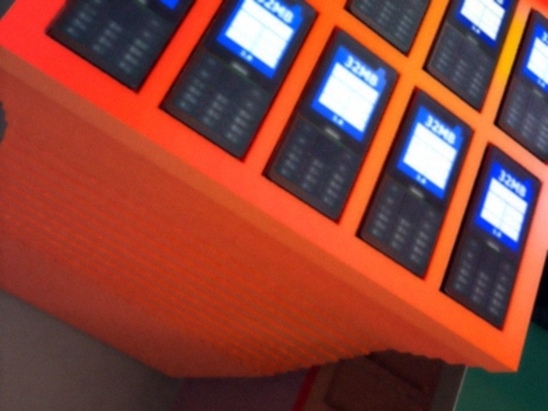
Of pixel (17, 397) and the black handsets @ (474, 251), which has the smaller depth?
Answer: the black handsets @ (474, 251)
Tell me the distance from the camera to pixel (102, 259). Roughly is fine.
Answer: about 71 centimeters
Pixel (139, 259) is how far from the camera? Roughly is fine.
Answer: about 67 centimeters
What's the camera's distance to pixel (396, 284)? Roughly is fine.
Answer: about 44 centimeters
